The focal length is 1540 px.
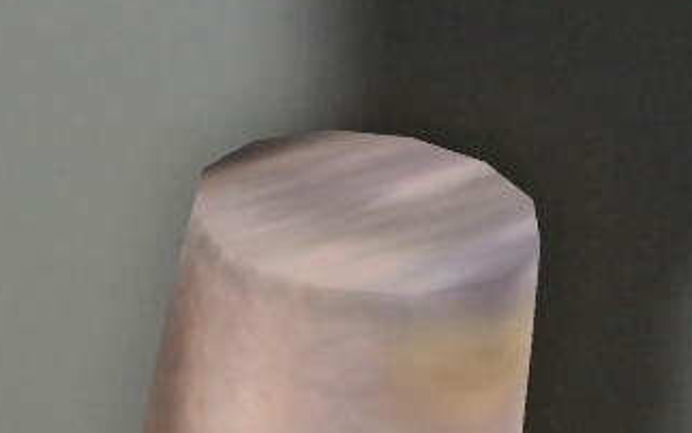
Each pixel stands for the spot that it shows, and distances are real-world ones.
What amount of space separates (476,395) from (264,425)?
0.039ft

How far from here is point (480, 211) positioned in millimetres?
89

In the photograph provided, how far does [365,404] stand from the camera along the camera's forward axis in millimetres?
82

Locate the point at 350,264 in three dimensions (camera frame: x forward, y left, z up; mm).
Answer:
(82, 0, -3)

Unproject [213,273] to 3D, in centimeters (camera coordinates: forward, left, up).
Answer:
(8.4, 0.7, -0.3)

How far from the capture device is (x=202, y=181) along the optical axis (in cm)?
8.9

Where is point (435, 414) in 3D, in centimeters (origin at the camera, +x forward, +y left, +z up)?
(8.3, -0.5, -1.1)

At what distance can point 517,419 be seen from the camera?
90 mm

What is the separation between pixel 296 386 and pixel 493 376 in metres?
0.01

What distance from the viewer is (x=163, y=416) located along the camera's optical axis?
0.291ft

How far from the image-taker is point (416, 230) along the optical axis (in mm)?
86

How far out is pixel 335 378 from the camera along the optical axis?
0.08 metres

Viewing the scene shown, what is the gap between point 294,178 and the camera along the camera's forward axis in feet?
0.30

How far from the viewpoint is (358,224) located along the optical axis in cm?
8.6
